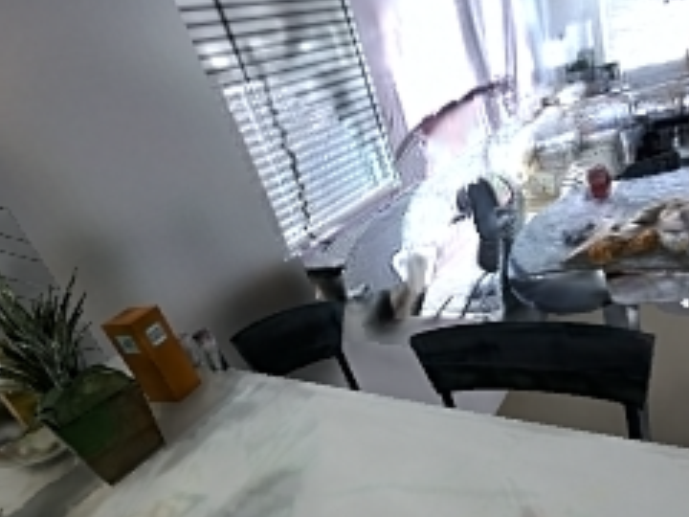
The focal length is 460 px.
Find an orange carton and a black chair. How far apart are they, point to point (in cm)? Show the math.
Orange carton: at (165, 380), depth ≈ 100.0 cm
Black chair: at (526, 366), depth ≈ 86.4 cm
Offset across the image ≈ 74.8 cm
Depth offset = 100.0 - 86.4 = 13.6 cm
Total distance = √(offset across the image² + depth offset²) = √(74.8² + 13.6²) = 76.0 cm
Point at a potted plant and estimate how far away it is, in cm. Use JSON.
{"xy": [116, 432], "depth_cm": 81.5}
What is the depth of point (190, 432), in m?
0.910
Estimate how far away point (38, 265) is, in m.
1.250
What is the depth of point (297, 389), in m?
0.936
